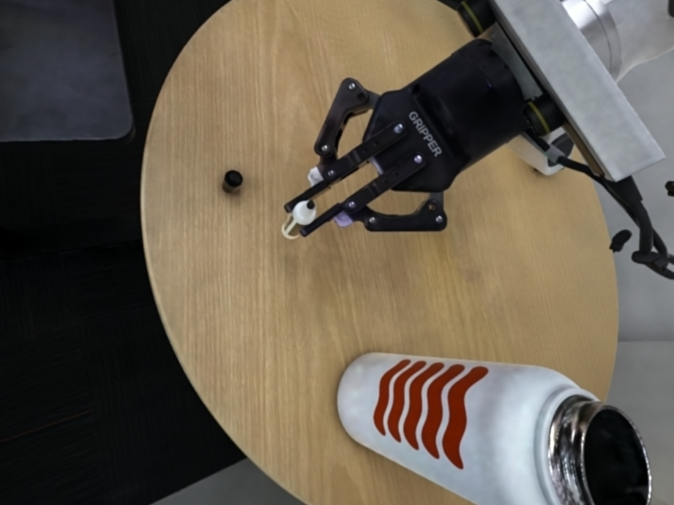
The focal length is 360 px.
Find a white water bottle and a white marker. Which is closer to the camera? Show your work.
White water bottle: pixel (472, 427), depth ≈ 21.3 cm
White marker: pixel (304, 215), depth ≈ 25.7 cm
Depths: 21.3 < 25.7
Answer: white water bottle
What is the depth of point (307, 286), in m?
0.38
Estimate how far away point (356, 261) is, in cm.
41.7
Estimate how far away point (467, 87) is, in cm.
22.5
